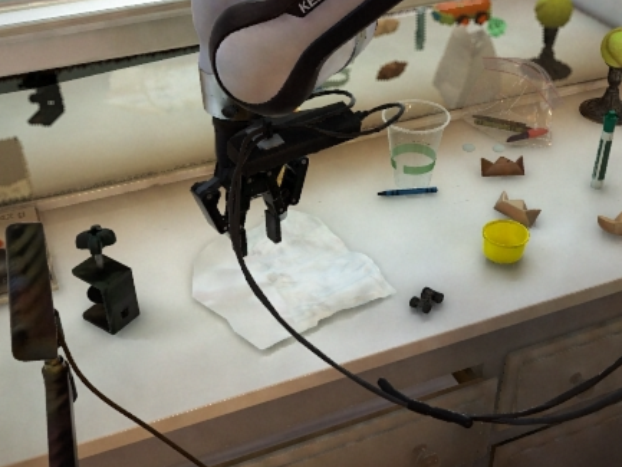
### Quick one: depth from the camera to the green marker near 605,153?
about 1171 mm

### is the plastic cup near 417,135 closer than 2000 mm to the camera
yes

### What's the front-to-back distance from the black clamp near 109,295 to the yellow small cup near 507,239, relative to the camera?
about 151 mm

